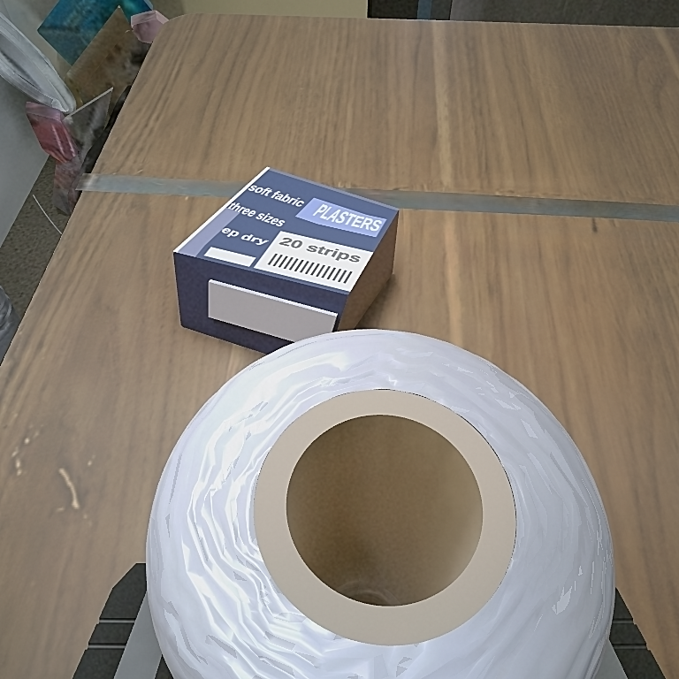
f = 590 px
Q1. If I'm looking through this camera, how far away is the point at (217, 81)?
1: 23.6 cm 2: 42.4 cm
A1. 2: 42.4 cm

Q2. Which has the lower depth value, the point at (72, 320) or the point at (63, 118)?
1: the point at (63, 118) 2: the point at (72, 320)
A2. 2: the point at (72, 320)

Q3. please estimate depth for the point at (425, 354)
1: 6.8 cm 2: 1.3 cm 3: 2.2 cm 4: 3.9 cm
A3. 1: 6.8 cm

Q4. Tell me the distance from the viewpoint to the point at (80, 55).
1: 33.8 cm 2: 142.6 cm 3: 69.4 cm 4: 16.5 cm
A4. 2: 142.6 cm

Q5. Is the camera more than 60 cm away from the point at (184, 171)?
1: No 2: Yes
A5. 1: No

